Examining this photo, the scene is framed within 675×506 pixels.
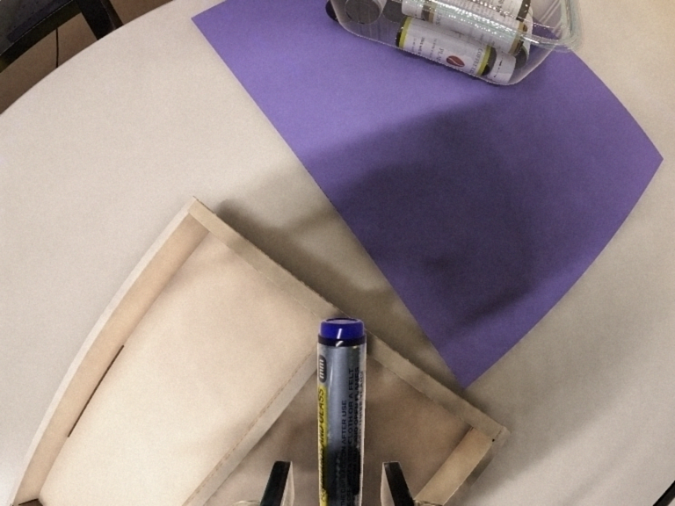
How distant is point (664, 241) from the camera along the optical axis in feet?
0.550

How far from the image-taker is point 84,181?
0.183m

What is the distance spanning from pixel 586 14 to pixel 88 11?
52.4 cm

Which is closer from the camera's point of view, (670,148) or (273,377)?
(273,377)

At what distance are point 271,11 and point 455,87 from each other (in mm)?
154

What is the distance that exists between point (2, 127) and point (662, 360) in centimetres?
60.3

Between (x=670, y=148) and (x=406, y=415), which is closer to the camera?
(x=406, y=415)

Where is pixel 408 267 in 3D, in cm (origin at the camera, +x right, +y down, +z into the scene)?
(3.5, 0.7, 16.4)

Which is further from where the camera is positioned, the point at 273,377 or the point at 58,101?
the point at 58,101

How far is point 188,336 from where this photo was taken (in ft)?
0.512

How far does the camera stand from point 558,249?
6.49 inches

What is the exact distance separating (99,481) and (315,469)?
0.445 feet

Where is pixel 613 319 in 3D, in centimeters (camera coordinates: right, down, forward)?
(16.9, 4.1, 15.6)

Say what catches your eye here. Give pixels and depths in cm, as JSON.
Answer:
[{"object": "marker", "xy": [343, 479], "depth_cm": 11.1}, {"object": "white bottle", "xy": [447, 55], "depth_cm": 17.9}]

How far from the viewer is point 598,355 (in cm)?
15.1

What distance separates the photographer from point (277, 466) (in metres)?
0.116

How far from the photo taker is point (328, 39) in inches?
8.03

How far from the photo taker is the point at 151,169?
0.600 ft
